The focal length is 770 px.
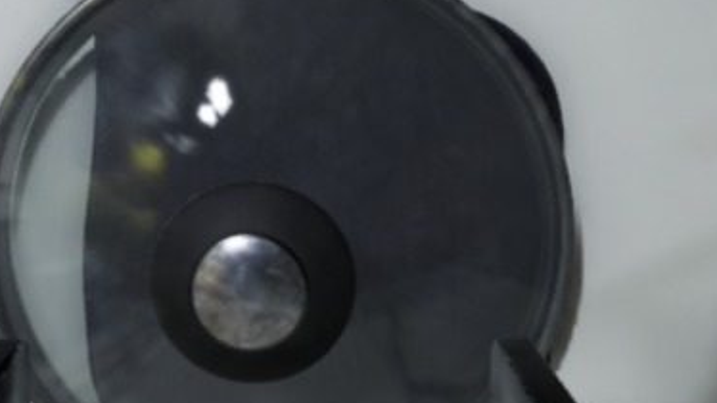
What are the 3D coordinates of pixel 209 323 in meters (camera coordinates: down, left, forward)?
(0.030, 0.038, 0.193)

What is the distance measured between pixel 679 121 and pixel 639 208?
0.03 m

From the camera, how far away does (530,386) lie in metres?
0.12

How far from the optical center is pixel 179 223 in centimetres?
19.5

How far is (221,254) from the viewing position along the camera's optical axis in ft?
0.62

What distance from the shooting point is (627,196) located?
27.9cm

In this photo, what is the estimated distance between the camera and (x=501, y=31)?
256mm

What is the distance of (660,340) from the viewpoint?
0.945 feet

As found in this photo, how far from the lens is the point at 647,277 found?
0.933 ft

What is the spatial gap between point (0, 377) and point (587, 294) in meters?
0.21

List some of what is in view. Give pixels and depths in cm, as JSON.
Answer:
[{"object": "glass pot lid", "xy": [219, 215], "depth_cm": 19.2}]

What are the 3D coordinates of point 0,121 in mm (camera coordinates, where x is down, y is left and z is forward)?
(-25, 111, 231)

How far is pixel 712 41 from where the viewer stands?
0.28 m
